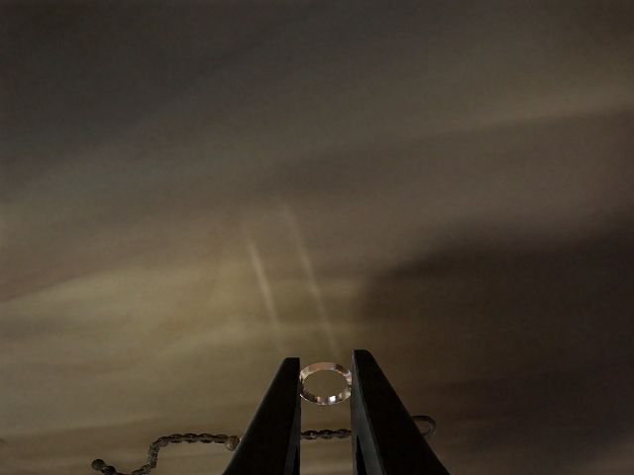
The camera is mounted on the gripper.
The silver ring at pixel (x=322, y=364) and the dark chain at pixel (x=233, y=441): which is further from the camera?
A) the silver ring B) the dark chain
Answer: B) the dark chain
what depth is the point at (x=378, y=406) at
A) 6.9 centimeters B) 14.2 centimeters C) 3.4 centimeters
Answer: A) 6.9 centimeters
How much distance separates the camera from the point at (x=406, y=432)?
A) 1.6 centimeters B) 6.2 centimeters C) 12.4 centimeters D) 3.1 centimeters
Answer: B) 6.2 centimeters
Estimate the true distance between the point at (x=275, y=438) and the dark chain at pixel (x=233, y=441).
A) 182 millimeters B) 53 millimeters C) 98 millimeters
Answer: C) 98 millimeters
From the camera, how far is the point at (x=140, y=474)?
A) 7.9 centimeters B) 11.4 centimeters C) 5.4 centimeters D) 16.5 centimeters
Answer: D) 16.5 centimeters
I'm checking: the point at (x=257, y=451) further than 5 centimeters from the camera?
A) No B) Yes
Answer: B) Yes
